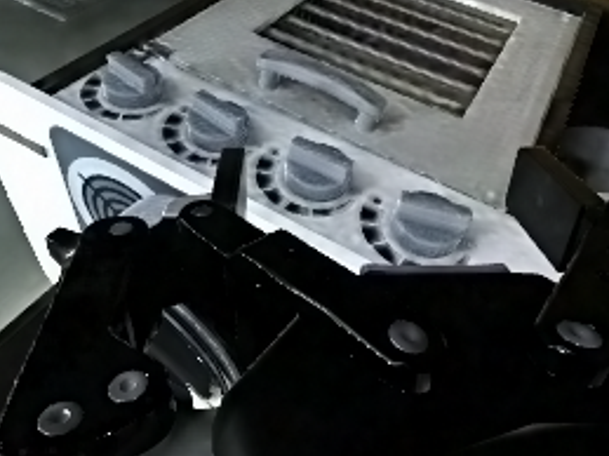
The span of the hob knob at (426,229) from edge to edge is 4 cm.
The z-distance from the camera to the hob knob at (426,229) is 26 cm.
